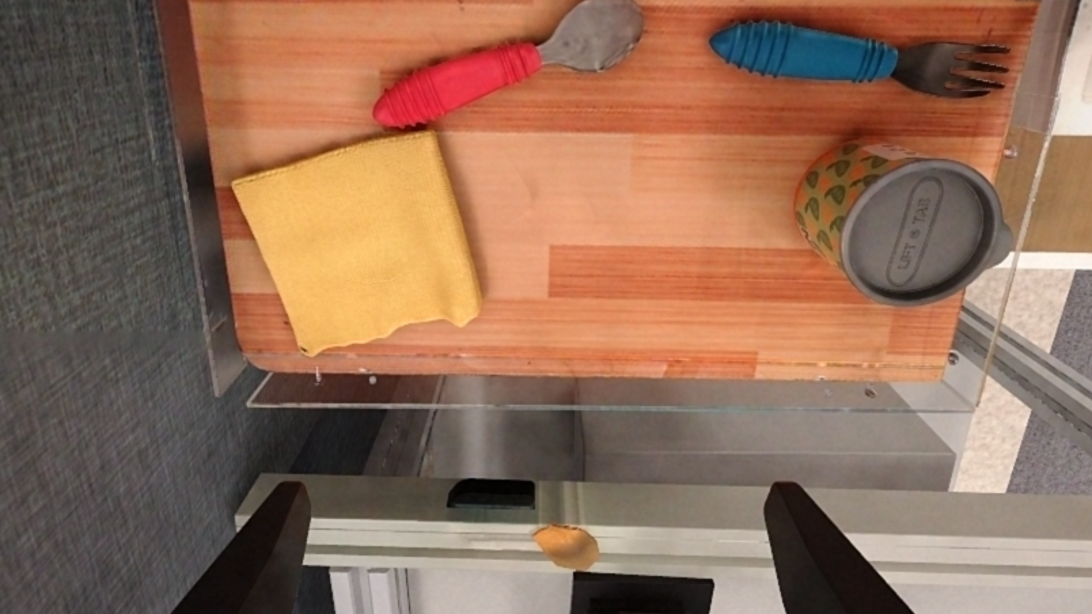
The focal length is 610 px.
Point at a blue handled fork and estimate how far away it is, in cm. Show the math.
Location: (835, 55)
Endpoints: (709, 42), (950, 69)
Size in the image = √((950 - 709)² + (69 - 42)²) = 243 px
Actual size ≈ 11.7 cm
Distance = focal length · actual size / size in the image = 610 · 11.7 / 243 = 29.4 cm
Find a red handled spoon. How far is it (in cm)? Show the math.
Location: (601, 29)
Endpoints: (383, 124), (643, 15)
Size in the image = √((643 - 383)² + (124 - 15)²) = 282 px
Actual size ≈ 13.3 cm
Distance = focal length · actual size / size in the image = 610 · 13.3 / 282 = 28.8 cm
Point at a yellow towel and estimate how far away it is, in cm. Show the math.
Location: (367, 212)
Endpoints: (331, 150), (386, 336)
Size in the image = √((386 - 331)² + (336 - 150)²) = 194 px
Actual size ≈ 10.3 cm
Distance = focal length · actual size / size in the image = 610 · 10.3 / 194 = 32.4 cm
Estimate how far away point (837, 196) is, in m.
0.275
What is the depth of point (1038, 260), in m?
0.405
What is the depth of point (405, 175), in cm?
30.3
